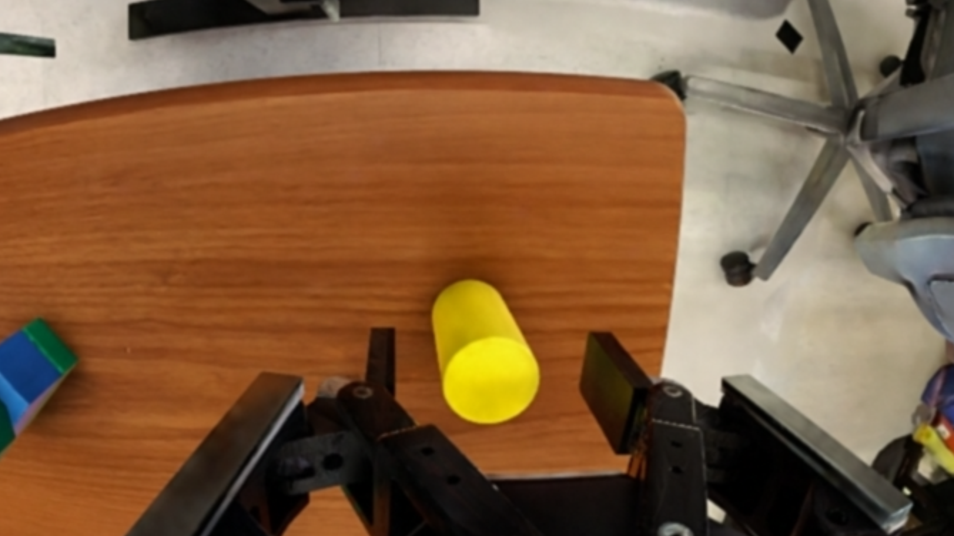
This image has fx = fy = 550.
camera-to-yellow round rod at pixel <478, 342> distance - 0.16 meters
camera-to-green bar at pixel <56, 349> distance - 0.22 meters
camera-to-blue block at pixel <20, 358> distance - 0.20 meters
object width the yellow round rod at pixel <478, 342> - 0.03 meters
